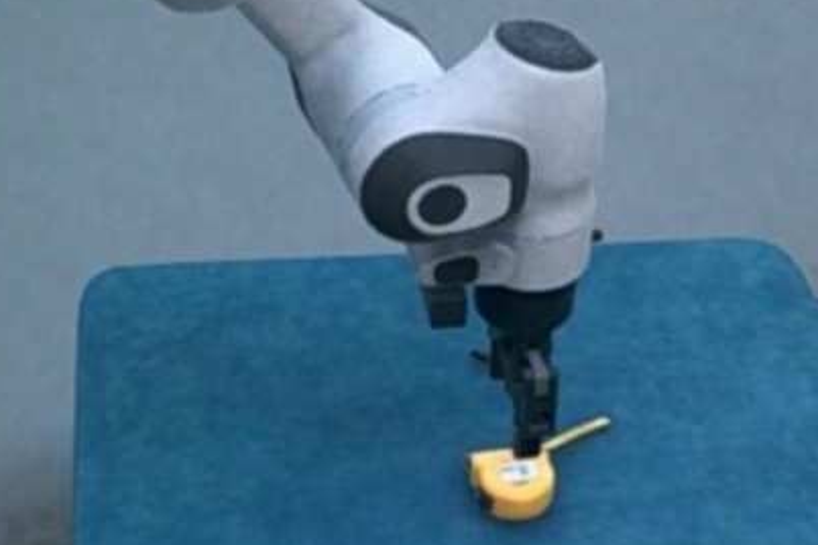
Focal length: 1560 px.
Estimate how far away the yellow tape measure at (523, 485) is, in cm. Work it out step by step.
True size ≈ 6.9 cm
Edges: (472, 485), (552, 485)
Size in the image = 552 - 472 = 80 px
Distance = focal length * true size / size in the image = 1560 * 6.9 / 80 = 134.6 cm
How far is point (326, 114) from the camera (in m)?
1.03
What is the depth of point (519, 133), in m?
1.00
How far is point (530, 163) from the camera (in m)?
1.02
